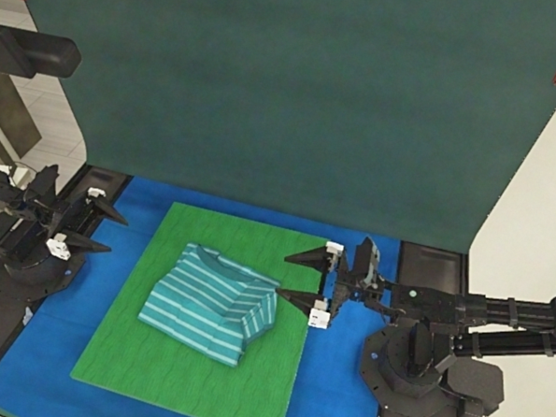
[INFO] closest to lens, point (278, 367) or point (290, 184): Point (278, 367).
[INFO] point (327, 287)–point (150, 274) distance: 44.7 centimetres.
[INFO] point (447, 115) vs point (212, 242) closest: Point (447, 115).
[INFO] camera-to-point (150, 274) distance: 101.4 centimetres.
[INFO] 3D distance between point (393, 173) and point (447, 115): 20.6 centimetres.
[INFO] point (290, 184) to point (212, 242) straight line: 27.9 centimetres.
